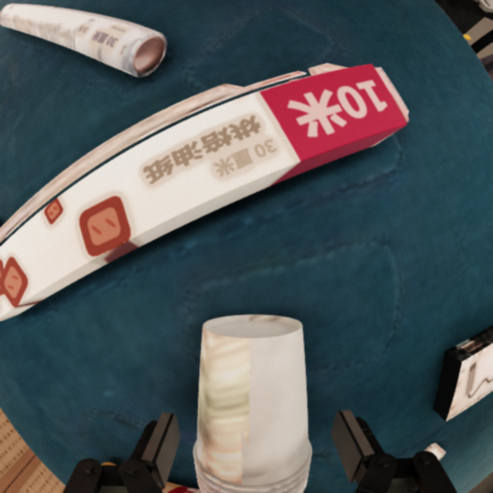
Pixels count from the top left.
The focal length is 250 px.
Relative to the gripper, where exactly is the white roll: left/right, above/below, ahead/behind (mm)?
left: 98mm, up: 236mm and forward: 6mm
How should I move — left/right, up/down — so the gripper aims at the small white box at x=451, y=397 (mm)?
right: 170mm and down: 34mm
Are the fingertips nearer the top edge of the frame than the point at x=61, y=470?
yes
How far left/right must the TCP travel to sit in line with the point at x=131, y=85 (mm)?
left: 89mm
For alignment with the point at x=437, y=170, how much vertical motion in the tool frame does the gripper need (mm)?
up: 152mm
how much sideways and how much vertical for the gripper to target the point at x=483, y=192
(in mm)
right: 204mm and up: 141mm
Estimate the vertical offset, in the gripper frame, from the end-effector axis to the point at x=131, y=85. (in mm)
up: 210mm
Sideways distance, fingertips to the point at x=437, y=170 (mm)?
right: 140mm
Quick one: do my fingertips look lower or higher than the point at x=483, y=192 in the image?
lower
